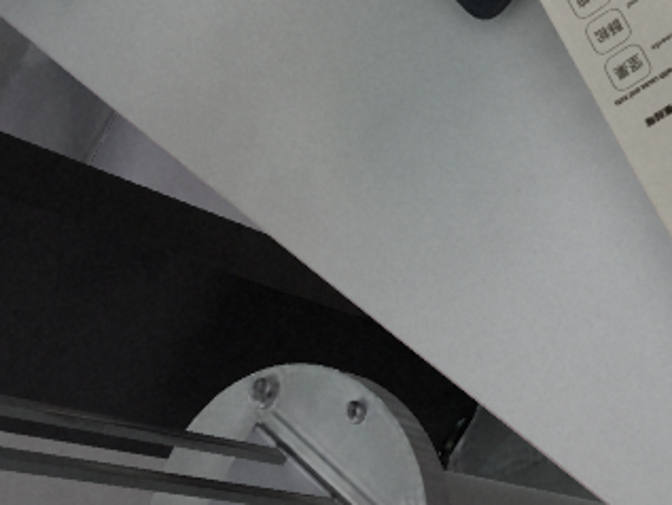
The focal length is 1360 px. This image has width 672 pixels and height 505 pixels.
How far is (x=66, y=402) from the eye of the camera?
0.88 meters

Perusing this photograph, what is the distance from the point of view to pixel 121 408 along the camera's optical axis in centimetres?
91.5

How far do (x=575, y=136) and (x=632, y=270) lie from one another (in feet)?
0.17

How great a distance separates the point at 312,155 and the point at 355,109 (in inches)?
0.96

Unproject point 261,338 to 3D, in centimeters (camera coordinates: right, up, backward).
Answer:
(-5.1, -5.9, -96.6)

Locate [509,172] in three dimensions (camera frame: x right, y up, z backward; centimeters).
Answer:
(5.9, 2.7, -46.2)

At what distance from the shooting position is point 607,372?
0.42m

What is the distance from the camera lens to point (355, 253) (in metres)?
0.49

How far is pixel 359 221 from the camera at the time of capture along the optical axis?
1.633 ft

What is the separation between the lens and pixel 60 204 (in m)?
0.83

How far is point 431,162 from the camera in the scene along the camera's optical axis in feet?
1.59

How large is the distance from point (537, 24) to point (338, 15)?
93 millimetres

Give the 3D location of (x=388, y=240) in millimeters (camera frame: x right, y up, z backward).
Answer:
(19, 4, -487)

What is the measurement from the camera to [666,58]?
0.38 m

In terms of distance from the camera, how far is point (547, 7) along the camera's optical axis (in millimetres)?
405
